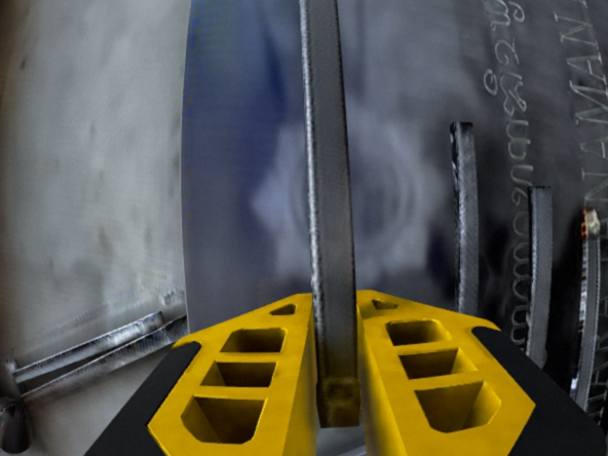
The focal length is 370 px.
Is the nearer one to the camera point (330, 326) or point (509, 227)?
point (330, 326)

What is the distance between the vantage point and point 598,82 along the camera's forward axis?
0.099m

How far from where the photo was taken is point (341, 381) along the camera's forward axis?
7.1 centimetres

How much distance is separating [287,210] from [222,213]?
20mm

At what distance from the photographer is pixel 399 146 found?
10.6cm

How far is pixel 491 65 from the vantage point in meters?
0.103

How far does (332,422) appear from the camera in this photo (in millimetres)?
71

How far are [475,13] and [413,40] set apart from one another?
27mm

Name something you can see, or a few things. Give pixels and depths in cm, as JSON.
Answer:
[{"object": "long chisel", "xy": [336, 362], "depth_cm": 7.2}]

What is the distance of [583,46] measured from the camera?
99 mm

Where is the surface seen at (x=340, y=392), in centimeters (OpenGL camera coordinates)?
(0.7, -3.4, -7.1)

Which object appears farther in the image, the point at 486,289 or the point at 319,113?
the point at 486,289

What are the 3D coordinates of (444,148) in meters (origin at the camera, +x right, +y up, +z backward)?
(0.042, 0.024, -0.105)

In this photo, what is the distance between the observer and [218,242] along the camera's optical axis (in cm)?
11.1

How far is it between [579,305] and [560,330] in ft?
0.037

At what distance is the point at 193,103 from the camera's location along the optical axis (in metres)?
0.111

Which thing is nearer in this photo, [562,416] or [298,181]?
[562,416]

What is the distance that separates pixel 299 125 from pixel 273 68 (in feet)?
0.069
